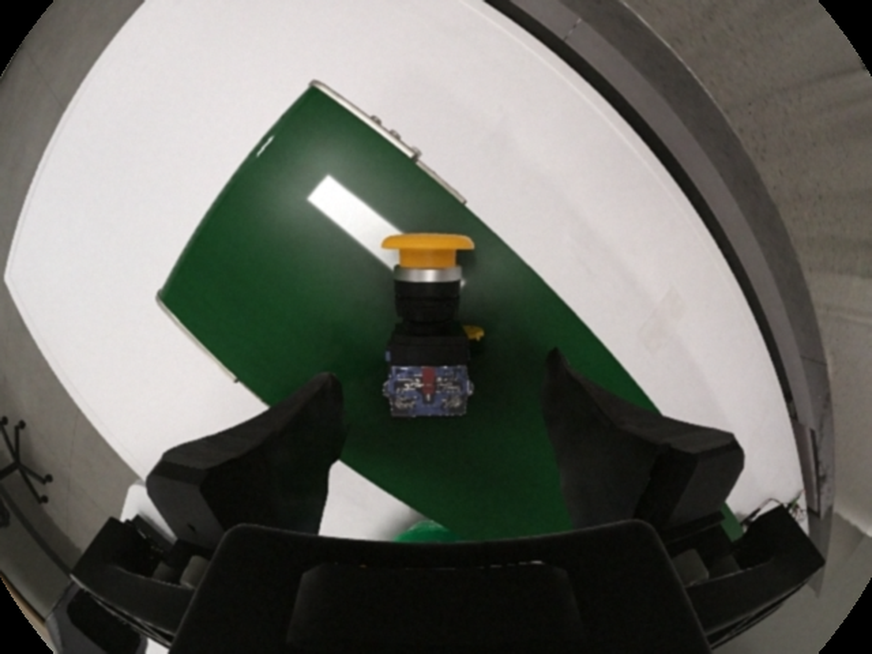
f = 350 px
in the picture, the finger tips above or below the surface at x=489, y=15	below
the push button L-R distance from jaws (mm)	left by 3
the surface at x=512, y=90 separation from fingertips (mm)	223
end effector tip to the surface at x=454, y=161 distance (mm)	169
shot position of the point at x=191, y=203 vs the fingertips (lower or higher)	higher
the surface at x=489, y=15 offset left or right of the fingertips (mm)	right by 37
